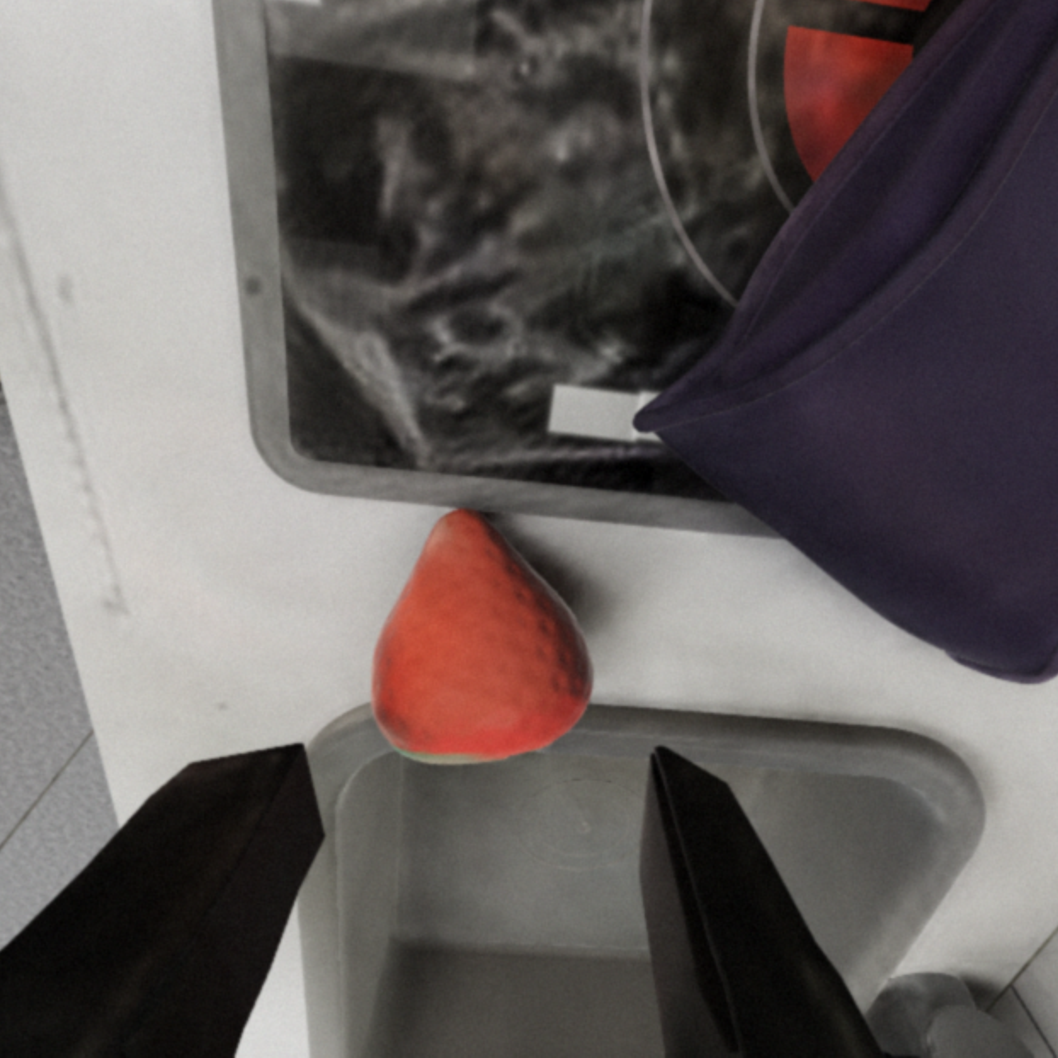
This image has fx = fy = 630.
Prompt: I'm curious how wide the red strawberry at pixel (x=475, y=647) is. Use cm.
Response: Probably around 3.6 cm.

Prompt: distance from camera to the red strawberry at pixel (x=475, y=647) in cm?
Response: Somewhere near 9.7 cm.

